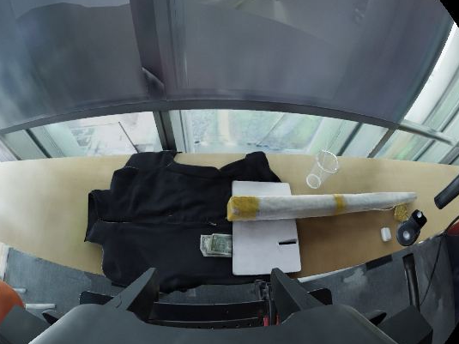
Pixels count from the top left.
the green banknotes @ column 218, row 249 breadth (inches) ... 3.3
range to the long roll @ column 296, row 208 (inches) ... 20.8
